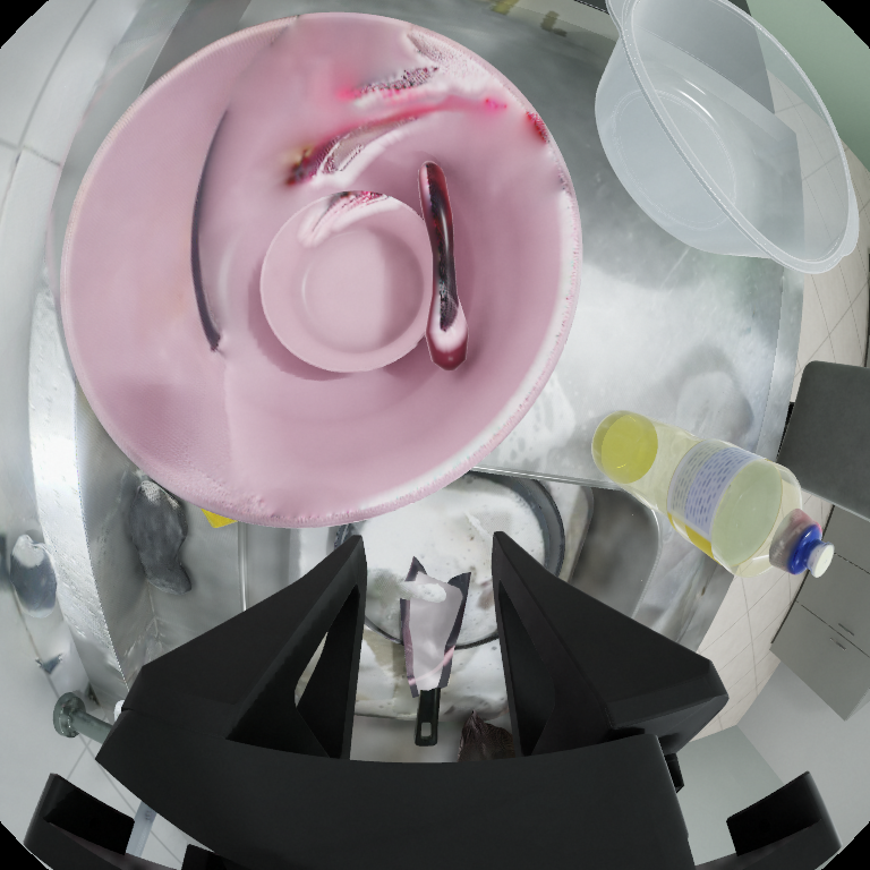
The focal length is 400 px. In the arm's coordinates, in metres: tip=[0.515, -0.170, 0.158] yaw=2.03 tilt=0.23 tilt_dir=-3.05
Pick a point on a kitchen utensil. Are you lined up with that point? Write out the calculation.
Kitchen utensil: pixel (426, 628)
Going straight down, the gripper lands at: (414, 459)
Error right in the picture ≈ 0.012 m
Error up in the picture ≈ -0.300 m
Picture right, in the arm's axes = (cos(yaw), sin(yaw)) = (cos(2.03), sin(2.03)) = (-0.443, 0.896)
Picture up, in the arm's axes = (-sin(yaw), cos(yaw)) = (-0.896, -0.443)
Move = error right × picture right + error up × picture up = 0.012 × (-0.443, 0.896) + (-0.300) × (-0.896, -0.443) = (0.263, 0.144) m
Target = tip + move = (0.515, -0.170) + (0.263, 0.144) = (0.778, -0.026) m
Distance to move = √(0.263² + 0.144²) = 0.300 m
Lined up (within 0.02 m)? 0.300 ≥ 0.02, so no
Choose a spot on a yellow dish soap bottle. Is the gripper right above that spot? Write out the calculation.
Yellow dish soap bottle: pixel (705, 482)
Going straight down, the gripper lands at: (414, 459)
Error right in the picture ≈ 0.161 m
Error up in the picture ≈ -0.014 m
Picture right, in the arm's axes = (cos(yaw), sin(yaw)) = (cos(2.03), sin(2.03)) = (-0.443, 0.896)
Picture up, in the arm's axes = (-sin(yaw), cos(yaw)) = (-0.896, -0.443)
Move = error right × picture right + error up × picture up = 0.161 × (-0.443, 0.896) + (-0.014) × (-0.896, -0.443) = (-0.059, 0.150) m
Target = tip + move = (0.515, -0.170) + (-0.059, 0.150) = (0.456, -0.020) m
Distance to move = √((-0.059)² + 0.150²) = 0.161 m
Lined up (within 0.02 m)? 0.161 ≥ 0.02, so no
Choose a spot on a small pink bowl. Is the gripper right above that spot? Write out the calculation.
Small pink bowl: pixel (316, 267)
Going straight down, the gripper lands at: (414, 459)
Error right in the picture ≈ -0.068 m
Error up in the picture ≈ 0.124 m
Picture right, in the arm's axes = (cos(yaw), sin(yaw)) = (cos(2.03), sin(2.03)) = (-0.443, 0.896)
Picture up, in the arm's axes = (-sin(yaw), cos(yaw)) = (-0.896, -0.443)
Move = error right × picture right + error up × picture up = -0.068 × (-0.443, 0.896) + 0.124 × (-0.896, -0.443) = (-0.081, -0.116) m
Target = tip + move = (0.515, -0.170) + (-0.081, -0.116) = (0.434, -0.286) m
Distance to move = √((-0.081)² + (-0.116)²) = 0.141 m
Lined up (within 0.02 m)? 0.141 ≥ 0.02, so no
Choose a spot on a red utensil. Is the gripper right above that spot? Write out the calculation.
Red utensil: pixel (446, 306)
Going straight down, the gripper lands at: (414, 459)
Error right in the picture ≈ 0.024 m
Error up in the picture ≈ 0.083 m
Picture right, in the arm's axes = (cos(yaw), sin(yaw)) = (cos(2.03), sin(2.03)) = (-0.443, 0.896)
Picture up, in the arm's axes = (-sin(yaw), cos(yaw)) = (-0.896, -0.443)
Move = error right × picture right + error up × picture up = 0.024 × (-0.443, 0.896) + 0.083 × (-0.896, -0.443) = (-0.085, -0.015) m
Target = tip + move = (0.515, -0.170) + (-0.085, -0.015) = (0.430, -0.185) m
Distance to move = √((-0.085)² + (-0.015)²) = 0.086 m
Lined up (within 0.02 m)? 0.086 ≥ 0.02, so no
